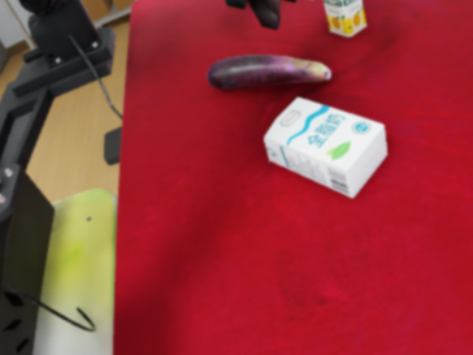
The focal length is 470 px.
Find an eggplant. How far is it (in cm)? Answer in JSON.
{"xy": [229, 72], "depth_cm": 57.6}
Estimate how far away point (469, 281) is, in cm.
32.3
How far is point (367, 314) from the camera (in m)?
0.342
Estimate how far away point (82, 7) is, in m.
0.692
